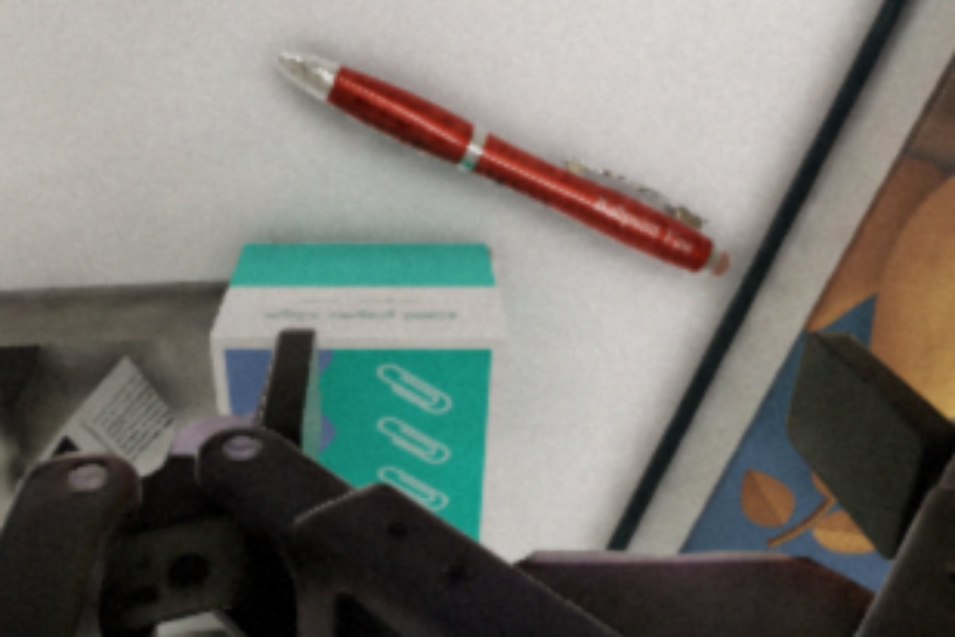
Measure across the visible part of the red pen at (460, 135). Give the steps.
Physical size ≈ 13.6 cm
Edges: (278, 52), (732, 260)
Apparent size = √((732 − 278)² + (260 − 52)²) = 499 px
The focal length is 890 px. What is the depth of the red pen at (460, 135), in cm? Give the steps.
Distance from the camera = focal length × physical size ÷ apparent size = 890 × 13.6 ÷ 499 = 24.3 cm
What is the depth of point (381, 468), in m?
0.228
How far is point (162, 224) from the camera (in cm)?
25.9
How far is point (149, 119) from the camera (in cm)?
24.4
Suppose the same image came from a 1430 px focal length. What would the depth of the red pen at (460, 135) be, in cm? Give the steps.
Distance from the camera = focal length × physical size ÷ apparent size = 1430 × 13.6 ÷ 499 = 39.0 cm
